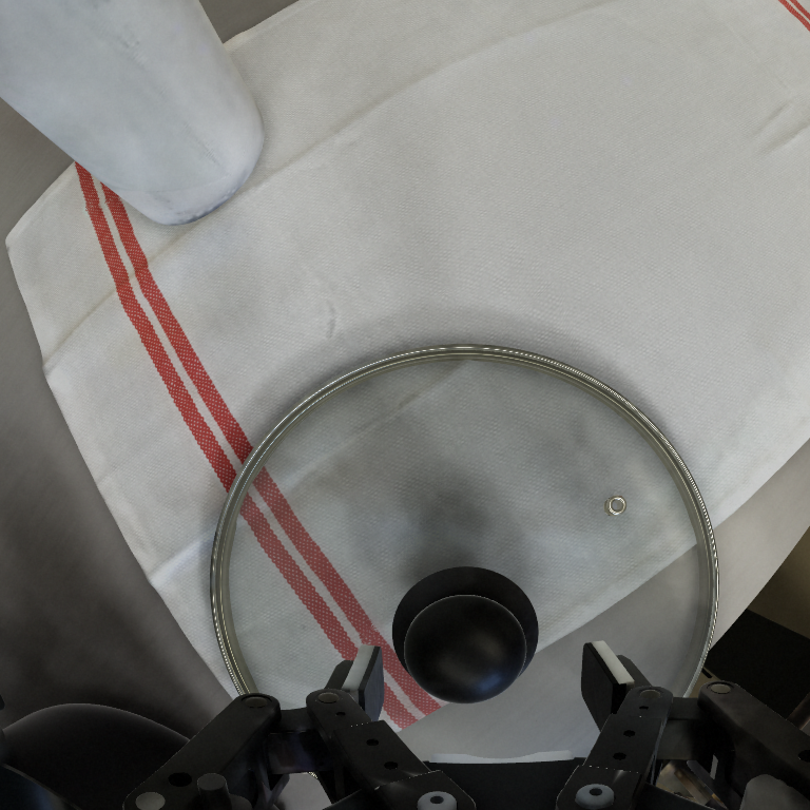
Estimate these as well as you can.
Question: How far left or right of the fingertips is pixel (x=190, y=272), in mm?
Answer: Looks like 153 millimeters left.

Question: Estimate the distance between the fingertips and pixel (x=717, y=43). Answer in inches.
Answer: The fingertips are 15.0 inches from pixel (x=717, y=43).

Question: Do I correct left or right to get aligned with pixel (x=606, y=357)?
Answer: I'm going with right.

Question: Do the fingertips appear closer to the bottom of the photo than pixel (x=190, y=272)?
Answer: Yes.

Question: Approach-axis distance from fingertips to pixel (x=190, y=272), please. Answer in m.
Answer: Something like 0.067 meters.

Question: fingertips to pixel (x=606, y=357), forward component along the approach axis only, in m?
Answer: Approximately 0.069 meters.

